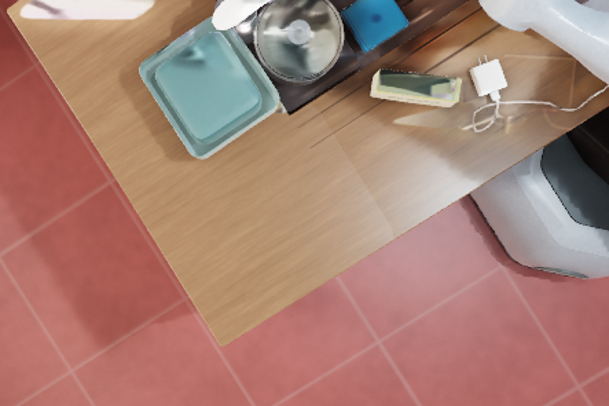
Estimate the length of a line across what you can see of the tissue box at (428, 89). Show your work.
Actual size ~ 15.9 cm
Edge pixels: (372, 83), (460, 93)
Size in the image = sqrt((460 - 372)**2 + (93 - 83)**2) = 89 px
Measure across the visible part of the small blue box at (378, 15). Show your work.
Actual size ~ 9.9 cm
Edge pixels: (352, 32), (397, 4)
Size in the image = sqrt((397 - 352)**2 + (32 - 4)**2) = 53 px
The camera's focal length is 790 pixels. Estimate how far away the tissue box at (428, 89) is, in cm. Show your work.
Distance = focal length * actual size / size in the image = 790 * 15.9 / 89 = 141.1 cm
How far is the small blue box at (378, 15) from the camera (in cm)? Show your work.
Distance = focal length * actual size / size in the image = 790 * 9.9 / 53 = 147.6 cm
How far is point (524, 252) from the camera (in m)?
2.020
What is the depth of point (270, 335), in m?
2.266
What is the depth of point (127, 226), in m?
2.282
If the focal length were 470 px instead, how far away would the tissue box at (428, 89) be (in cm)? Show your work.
Distance = focal length * actual size / size in the image = 470 * 15.9 / 89 = 84.0 cm
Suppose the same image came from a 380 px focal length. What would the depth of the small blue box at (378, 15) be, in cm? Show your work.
Distance = focal length * actual size / size in the image = 380 * 9.9 / 53 = 71.0 cm
